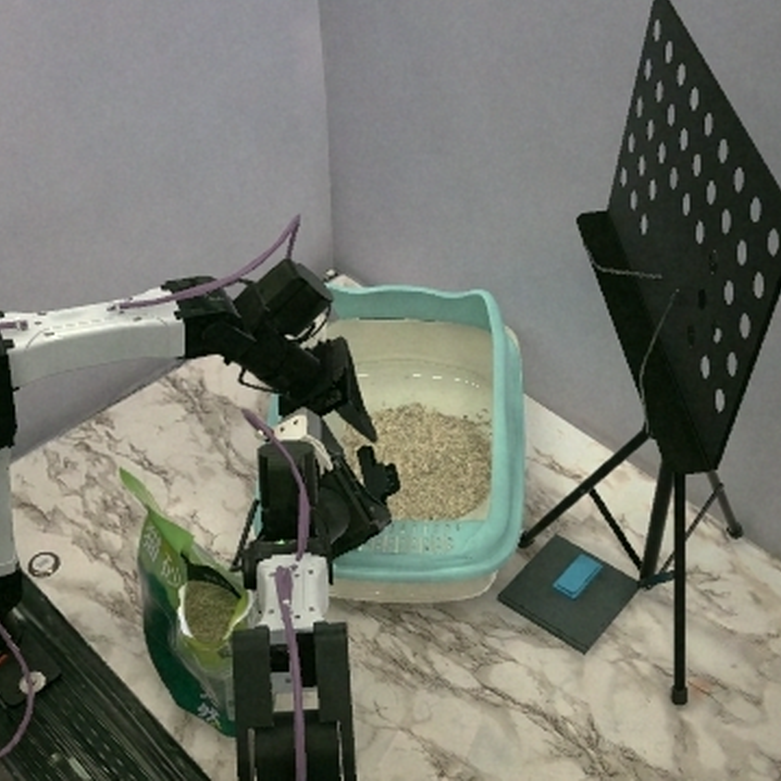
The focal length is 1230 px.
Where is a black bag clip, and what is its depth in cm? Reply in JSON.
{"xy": [386, 475], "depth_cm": 141.0}
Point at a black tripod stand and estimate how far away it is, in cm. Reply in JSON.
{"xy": [664, 333], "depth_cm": 119.7}
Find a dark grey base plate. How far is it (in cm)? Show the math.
Position in the image: (538, 573)
Edges: (526, 565), (614, 619)
Apparent size = √((614 − 526)² + (619 − 565)²) = 103 px
Real size ≈ 12.7 cm
Distance = focal length × real size ÷ apparent size = 1230 × 12.7 ÷ 103 = 151.7 cm
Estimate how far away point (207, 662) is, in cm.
127.5
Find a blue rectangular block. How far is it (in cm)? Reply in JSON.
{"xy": [575, 584], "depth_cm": 150.9}
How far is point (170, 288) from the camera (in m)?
1.287
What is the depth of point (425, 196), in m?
1.773
